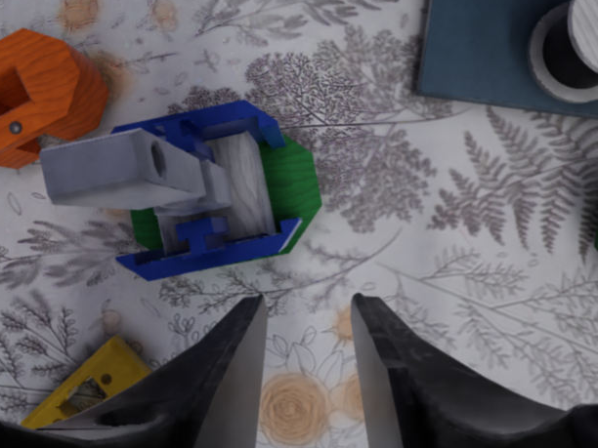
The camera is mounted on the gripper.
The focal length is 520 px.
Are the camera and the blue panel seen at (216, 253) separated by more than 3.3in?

Yes

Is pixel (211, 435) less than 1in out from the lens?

No

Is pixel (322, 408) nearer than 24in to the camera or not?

Yes

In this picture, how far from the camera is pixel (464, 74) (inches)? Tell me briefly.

Estimated at 10.2in.

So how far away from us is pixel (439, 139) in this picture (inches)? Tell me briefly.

Its depth is about 10.6in.

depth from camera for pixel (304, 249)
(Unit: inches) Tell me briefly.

10.7in, roughly.

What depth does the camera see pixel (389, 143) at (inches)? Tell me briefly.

Maybe 10.7in.

